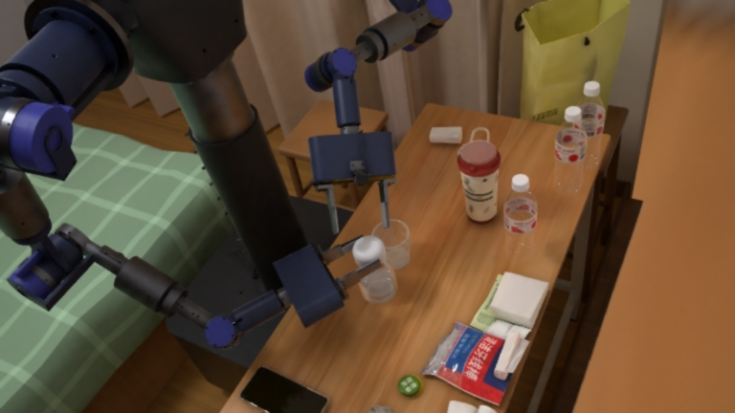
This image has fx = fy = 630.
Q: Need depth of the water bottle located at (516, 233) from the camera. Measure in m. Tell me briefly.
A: Roughly 1.21m from the viewpoint.
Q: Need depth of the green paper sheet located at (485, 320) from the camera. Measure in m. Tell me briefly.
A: Roughly 1.21m from the viewpoint.
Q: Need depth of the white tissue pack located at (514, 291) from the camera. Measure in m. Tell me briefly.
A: Roughly 1.20m from the viewpoint.
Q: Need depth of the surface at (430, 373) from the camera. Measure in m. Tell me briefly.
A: Roughly 1.14m from the viewpoint.
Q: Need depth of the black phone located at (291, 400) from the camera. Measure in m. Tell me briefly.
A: Roughly 1.15m from the viewpoint.
